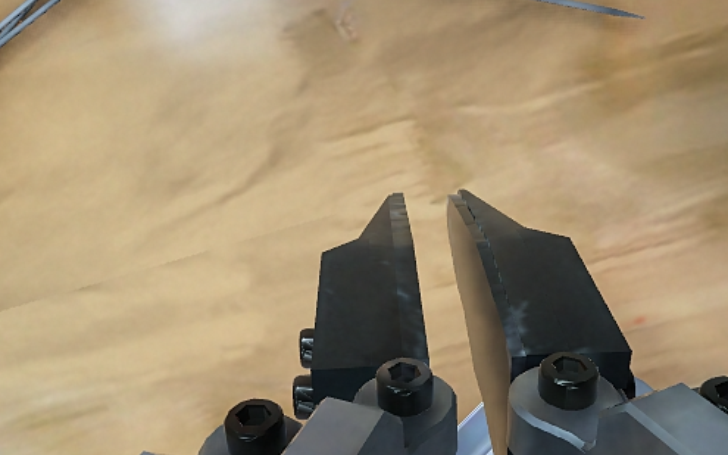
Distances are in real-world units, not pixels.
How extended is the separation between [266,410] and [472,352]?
51 millimetres

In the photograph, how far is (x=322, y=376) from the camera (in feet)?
0.250

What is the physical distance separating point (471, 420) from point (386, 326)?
0.162 meters

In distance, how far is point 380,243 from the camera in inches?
3.99

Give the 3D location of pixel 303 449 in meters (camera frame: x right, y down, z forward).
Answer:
(-0.004, 0.016, 0.052)

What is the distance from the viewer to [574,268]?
0.299 feet

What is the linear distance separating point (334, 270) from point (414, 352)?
2.1 centimetres

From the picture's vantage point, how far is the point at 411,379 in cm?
6.8

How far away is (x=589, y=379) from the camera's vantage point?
0.212ft

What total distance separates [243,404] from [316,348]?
0.65 inches

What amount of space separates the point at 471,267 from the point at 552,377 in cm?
4.0

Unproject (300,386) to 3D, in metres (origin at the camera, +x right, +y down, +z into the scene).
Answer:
(-0.007, 0.018, 0.084)

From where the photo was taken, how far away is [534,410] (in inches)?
2.58

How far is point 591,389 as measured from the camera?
65 mm

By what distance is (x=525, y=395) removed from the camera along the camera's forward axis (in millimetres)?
67

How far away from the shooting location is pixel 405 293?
88mm

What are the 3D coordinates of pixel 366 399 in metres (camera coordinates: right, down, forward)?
(0.000, 0.016, 0.068)
